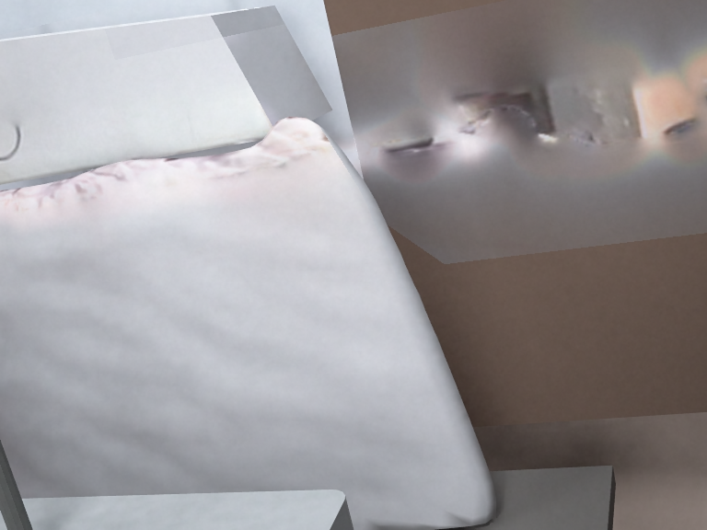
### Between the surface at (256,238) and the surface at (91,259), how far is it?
Around 147 millimeters.

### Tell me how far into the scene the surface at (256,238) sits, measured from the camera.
It's roughly 796 millimeters from the lens.

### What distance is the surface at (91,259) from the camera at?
It's roughly 838 millimeters from the lens.

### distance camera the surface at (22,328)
I'd estimate 888 millimeters.

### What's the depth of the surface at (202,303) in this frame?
I'd say 826 millimeters.

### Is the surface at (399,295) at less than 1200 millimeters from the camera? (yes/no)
yes

